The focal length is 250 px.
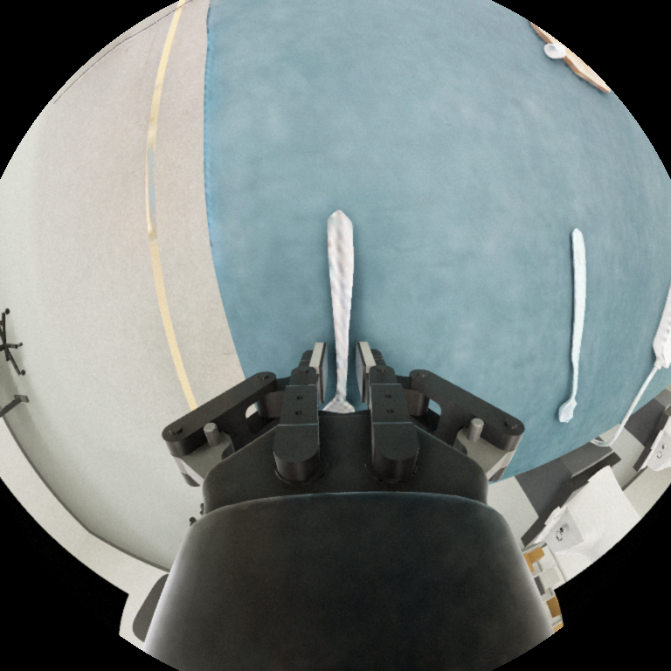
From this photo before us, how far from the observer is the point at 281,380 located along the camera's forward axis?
0.393 ft

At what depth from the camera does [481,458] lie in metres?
0.068

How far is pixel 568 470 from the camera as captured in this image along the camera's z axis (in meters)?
0.256

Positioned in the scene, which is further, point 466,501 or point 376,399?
point 376,399

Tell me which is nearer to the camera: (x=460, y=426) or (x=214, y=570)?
(x=214, y=570)

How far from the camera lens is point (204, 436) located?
78 mm

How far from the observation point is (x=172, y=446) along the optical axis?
0.068 m

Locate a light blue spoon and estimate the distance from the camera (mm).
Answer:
[568, 407], 182 mm

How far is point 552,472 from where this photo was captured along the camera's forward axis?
0.967ft

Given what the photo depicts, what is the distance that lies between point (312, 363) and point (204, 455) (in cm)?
7.0

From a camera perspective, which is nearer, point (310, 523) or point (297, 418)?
point (310, 523)

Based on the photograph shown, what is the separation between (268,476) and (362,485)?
0.082ft

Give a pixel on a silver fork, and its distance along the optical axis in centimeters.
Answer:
(339,225), 13.8 centimeters

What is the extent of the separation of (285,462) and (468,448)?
6.1 centimetres

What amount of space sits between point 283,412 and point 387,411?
0.112 ft

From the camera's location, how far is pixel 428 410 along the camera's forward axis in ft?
0.382

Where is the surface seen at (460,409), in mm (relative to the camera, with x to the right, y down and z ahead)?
(47, 28, 86)

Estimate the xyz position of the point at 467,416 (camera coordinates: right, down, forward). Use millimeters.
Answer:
(49, 30, 83)

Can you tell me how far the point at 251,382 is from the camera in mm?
108
